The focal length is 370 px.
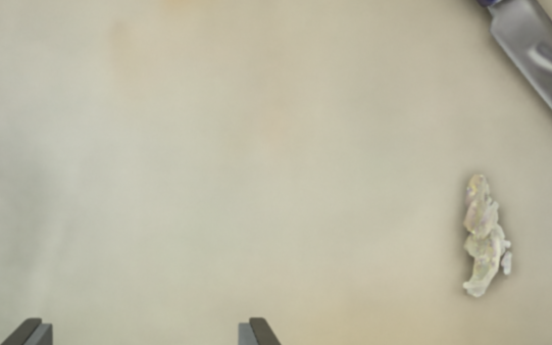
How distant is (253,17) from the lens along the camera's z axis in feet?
0.62

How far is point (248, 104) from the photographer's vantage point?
0.19 metres

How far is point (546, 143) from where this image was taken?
8.85 inches

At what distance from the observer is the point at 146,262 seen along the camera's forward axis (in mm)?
179

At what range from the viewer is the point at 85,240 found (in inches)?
6.74

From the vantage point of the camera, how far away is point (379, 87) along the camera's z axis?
0.671 ft

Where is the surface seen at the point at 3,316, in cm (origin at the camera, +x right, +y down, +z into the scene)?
(-13.7, 7.3, 16.2)

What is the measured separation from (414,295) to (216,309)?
9.8 cm

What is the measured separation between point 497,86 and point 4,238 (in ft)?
0.85

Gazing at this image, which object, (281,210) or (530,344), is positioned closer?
(281,210)

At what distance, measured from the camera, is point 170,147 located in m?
0.18

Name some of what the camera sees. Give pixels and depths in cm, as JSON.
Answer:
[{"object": "food scraps", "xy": [485, 249], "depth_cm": 21.2}]

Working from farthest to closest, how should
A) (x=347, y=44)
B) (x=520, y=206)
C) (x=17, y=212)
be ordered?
1. (x=520, y=206)
2. (x=347, y=44)
3. (x=17, y=212)

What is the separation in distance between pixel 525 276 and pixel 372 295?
7.5 centimetres

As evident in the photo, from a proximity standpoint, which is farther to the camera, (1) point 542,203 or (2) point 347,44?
(1) point 542,203

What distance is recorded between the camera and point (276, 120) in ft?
0.63

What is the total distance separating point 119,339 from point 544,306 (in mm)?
209

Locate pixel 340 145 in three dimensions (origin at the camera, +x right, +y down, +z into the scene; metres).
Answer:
(0.028, -0.014, 0.201)
